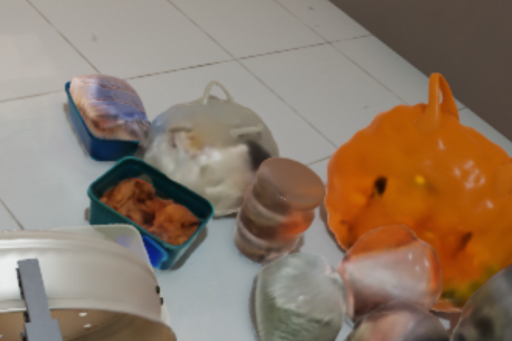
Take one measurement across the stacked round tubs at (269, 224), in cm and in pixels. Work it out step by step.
Real span ≈ 19.2 cm
Edges: (252, 260), (300, 163)
Span in the image = √((300 − 252)² + (260 − 163)²) = 108 px
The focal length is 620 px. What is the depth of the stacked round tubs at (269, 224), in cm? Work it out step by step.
Distance from the camera = focal length × real span ÷ span in the image = 620 × 19.2 ÷ 108 = 110.2 cm
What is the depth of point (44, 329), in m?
0.394
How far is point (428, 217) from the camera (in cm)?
104.8
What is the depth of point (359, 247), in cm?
104.9
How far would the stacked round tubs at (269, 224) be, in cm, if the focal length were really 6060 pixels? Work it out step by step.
Distance from the camera = focal length × real span ÷ span in the image = 6060 × 19.2 ÷ 108 = 1077.3 cm
